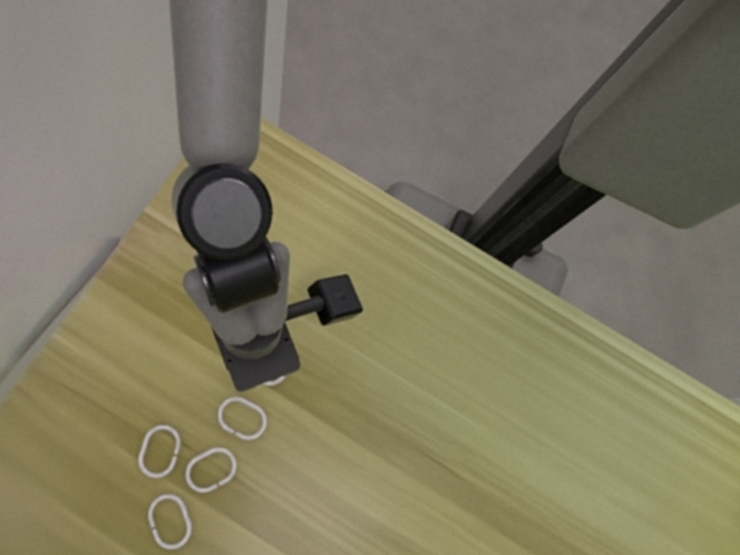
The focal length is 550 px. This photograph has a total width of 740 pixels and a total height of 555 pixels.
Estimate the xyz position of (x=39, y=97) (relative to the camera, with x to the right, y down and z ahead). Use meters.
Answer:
(-0.247, -0.131, 0.385)

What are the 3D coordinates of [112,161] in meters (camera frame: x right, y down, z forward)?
(-0.253, -0.110, 0.506)

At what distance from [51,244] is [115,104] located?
14.7 centimetres

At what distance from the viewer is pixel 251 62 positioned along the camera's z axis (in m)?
0.341

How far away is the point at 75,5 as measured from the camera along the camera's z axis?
0.377 m

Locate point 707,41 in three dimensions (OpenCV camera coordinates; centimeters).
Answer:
(24.7, -17.4, 46.4)

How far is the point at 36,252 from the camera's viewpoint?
0.481m

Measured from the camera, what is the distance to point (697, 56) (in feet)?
1.559

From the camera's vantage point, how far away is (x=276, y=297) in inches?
17.13

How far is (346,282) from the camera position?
1.753 ft

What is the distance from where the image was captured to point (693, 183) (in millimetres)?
587

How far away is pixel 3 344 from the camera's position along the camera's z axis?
20.88 inches

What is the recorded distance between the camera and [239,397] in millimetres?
578
